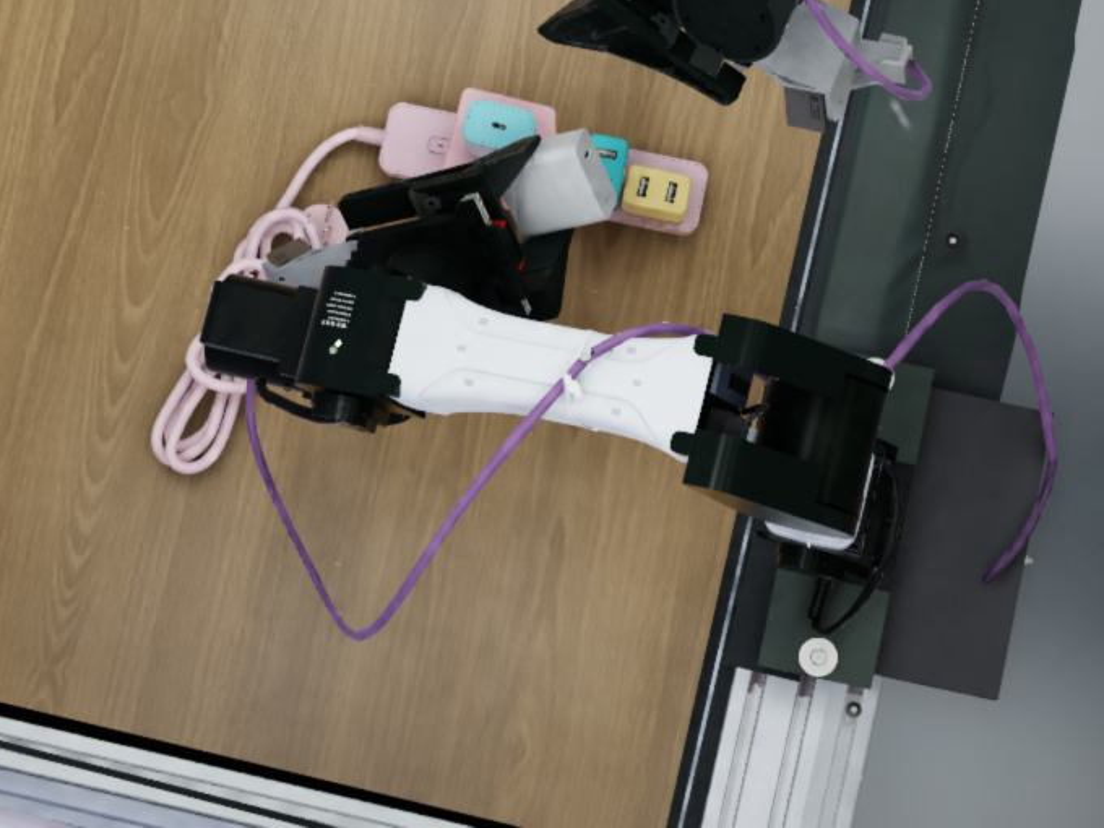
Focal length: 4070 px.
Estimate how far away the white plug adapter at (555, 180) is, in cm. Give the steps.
Real span ~ 5.5 cm
Endpoints: (545, 137), (568, 228)
Apparent span = sqrt((568 - 545)**2 + (228 - 137)**2) = 94 px
Depth = focal length * real span / apparent span = 4070 * 5.5 / 94 = 238.1 cm
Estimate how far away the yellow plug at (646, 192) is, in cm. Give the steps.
Real span ~ 4.1 cm
Endpoints: (623, 188), (688, 201)
Apparent span = sqrt((688 - 623)**2 + (201 - 188)**2) = 66 px
Depth = focal length * real span / apparent span = 4070 * 4.1 / 66 = 252.8 cm
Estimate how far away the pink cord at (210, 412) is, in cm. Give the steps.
Real span ~ 4.3 cm
Endpoints: (170, 394), (233, 422)
Apparent span = sqrt((233 - 170)**2 + (422 - 394)**2) = 69 px
Depth = focal length * real span / apparent span = 4070 * 4.3 / 69 = 253.6 cm
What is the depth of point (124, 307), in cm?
256.1
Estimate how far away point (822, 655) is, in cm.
248.4
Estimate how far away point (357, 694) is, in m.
2.520
